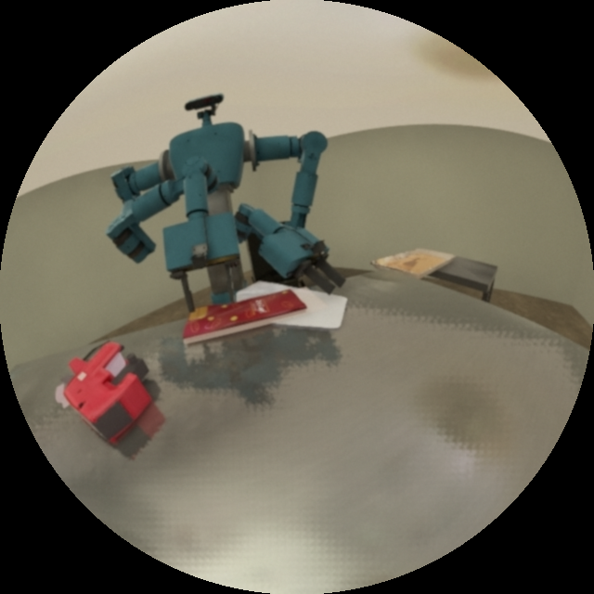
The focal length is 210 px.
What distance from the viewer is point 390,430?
0.144 metres

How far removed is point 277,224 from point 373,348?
33.8 centimetres

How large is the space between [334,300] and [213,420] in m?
0.309

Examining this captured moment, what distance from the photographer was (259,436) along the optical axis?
0.156 meters

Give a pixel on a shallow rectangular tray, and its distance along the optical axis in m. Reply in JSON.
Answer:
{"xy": [439, 254], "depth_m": 0.748}

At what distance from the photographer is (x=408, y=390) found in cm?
18.1

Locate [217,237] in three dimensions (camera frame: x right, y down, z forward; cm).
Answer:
(-14.2, -10.7, 33.8)

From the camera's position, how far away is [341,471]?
0.383 feet

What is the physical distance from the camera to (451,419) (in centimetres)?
13.2

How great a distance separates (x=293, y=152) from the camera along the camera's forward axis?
0.632 metres

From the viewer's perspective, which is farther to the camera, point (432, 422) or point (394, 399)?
point (394, 399)

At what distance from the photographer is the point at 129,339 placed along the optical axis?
338 millimetres

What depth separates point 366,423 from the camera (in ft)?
0.514

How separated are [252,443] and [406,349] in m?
0.218

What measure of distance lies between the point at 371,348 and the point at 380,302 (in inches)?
6.01

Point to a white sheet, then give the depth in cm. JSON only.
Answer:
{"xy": [320, 317], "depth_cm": 35.2}

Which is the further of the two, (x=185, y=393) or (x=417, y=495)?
(x=185, y=393)

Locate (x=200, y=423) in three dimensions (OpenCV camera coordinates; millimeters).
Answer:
(-99, 131, 168)

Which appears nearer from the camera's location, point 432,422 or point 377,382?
point 432,422
